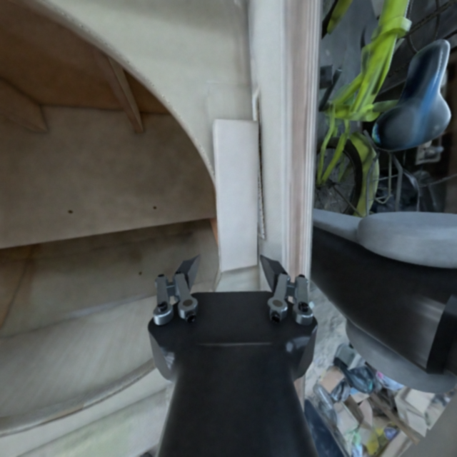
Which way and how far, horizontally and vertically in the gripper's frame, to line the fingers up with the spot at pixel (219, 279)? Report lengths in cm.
left: 1.5 cm, then down: 4.1 cm
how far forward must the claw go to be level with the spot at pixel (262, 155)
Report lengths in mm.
11 mm
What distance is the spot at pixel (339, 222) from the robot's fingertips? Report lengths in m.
0.323 m
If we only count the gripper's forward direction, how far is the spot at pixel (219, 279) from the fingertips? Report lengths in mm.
7 mm
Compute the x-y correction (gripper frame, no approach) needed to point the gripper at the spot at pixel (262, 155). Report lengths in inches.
right: 1.5 in, then up: 4.9 in
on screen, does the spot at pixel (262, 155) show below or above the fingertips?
above
